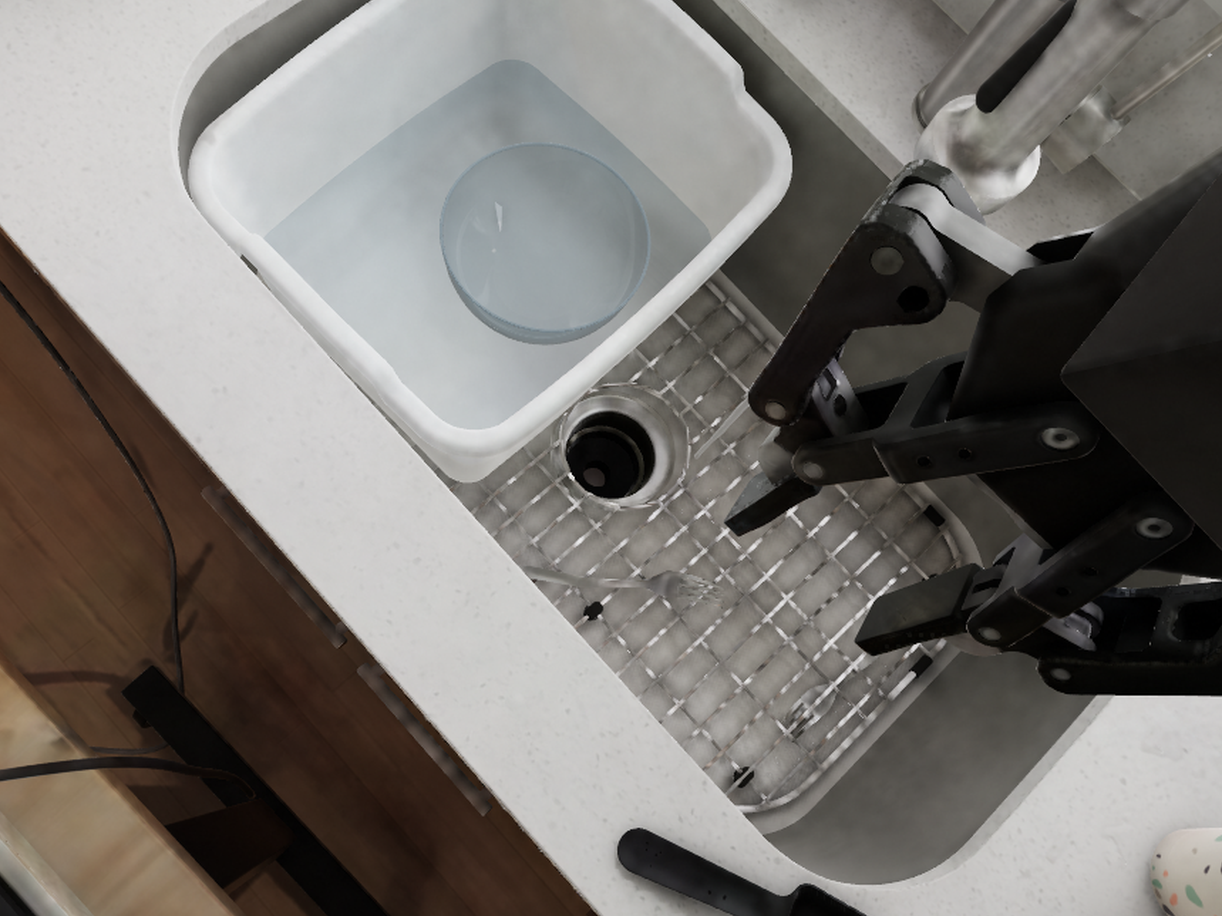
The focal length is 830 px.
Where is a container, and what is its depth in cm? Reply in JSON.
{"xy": [583, 209], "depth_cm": 70.8}
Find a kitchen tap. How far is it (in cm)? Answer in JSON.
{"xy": [1007, 125], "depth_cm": 34.5}
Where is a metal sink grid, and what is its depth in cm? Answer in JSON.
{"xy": [921, 667], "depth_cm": 73.5}
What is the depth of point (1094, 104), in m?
0.519
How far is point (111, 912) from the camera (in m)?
0.592
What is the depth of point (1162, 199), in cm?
13.7
